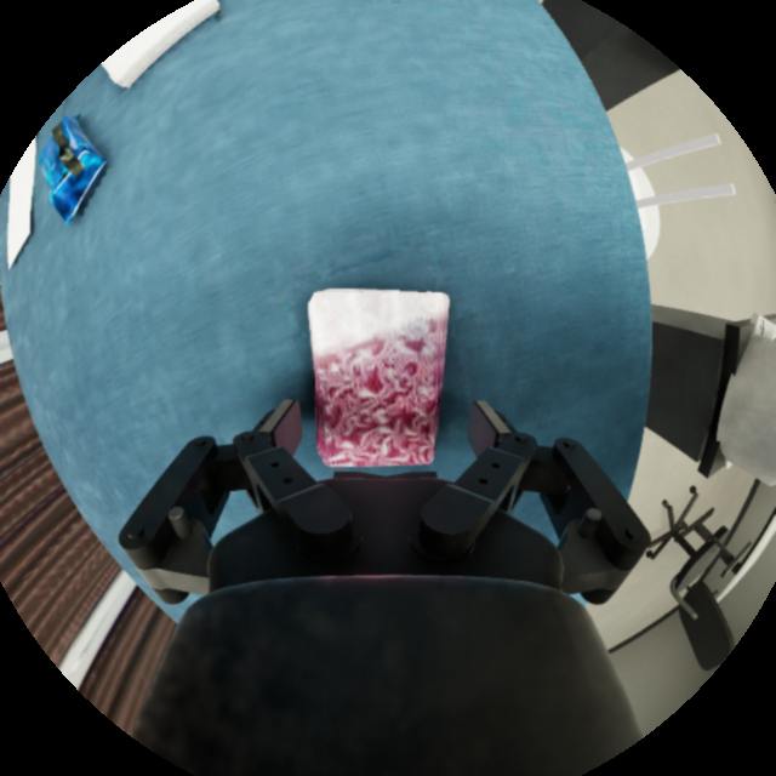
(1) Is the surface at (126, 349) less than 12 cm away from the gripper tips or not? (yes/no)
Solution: no
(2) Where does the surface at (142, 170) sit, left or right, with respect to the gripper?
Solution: left
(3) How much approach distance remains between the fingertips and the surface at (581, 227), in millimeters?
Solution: 13
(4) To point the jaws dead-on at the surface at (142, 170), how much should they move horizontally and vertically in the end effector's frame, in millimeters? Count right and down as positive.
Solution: [-155, -159]
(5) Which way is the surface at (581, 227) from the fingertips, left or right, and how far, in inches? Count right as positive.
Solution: 4
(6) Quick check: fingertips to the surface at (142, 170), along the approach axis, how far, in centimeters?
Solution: 1
